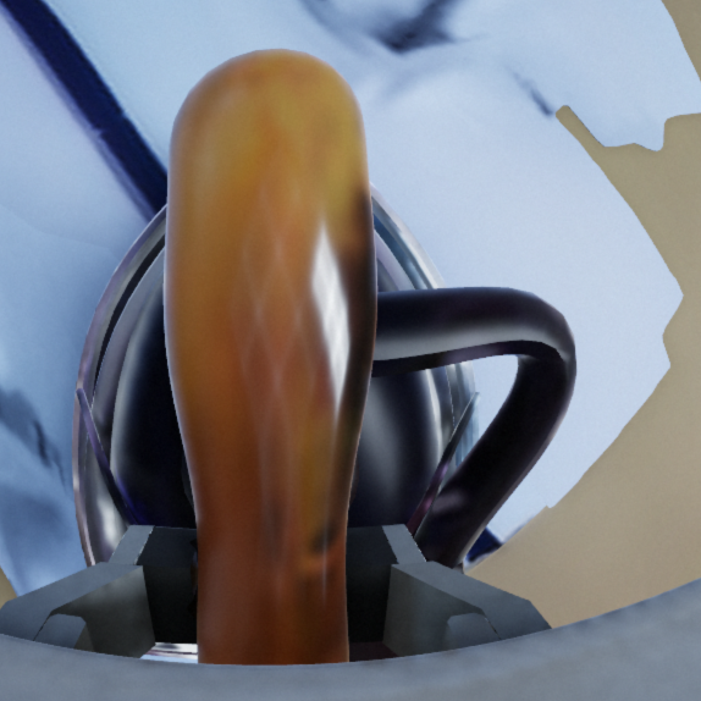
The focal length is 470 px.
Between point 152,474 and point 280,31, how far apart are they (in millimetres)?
197

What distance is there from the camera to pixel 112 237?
0.614ft

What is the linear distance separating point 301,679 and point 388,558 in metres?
0.040

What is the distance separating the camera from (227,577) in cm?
6.2

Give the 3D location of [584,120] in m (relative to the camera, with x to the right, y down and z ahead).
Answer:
(0.126, -0.120, 0.209)

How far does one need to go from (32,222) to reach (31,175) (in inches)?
0.94

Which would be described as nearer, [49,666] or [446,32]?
[49,666]

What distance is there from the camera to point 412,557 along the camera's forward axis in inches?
2.99

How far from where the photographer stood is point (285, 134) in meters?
0.058

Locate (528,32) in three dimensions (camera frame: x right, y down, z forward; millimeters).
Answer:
(98, -166, 199)

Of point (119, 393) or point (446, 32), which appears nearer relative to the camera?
point (119, 393)

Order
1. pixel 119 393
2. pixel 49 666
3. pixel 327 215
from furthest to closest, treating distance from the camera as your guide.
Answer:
pixel 119 393 → pixel 327 215 → pixel 49 666

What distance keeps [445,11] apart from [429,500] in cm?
21.3

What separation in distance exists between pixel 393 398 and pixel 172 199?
0.074 m

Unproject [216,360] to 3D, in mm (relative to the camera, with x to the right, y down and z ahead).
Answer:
(-17, 1, 59)

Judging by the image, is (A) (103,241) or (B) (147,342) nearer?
(B) (147,342)

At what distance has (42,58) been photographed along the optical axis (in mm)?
169

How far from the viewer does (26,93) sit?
0.170 m

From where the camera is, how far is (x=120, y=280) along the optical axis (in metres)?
0.141

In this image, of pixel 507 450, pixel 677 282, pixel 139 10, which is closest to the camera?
pixel 507 450

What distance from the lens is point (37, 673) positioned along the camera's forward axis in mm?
30

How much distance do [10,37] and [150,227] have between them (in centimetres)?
17.0

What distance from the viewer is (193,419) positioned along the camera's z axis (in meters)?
0.063
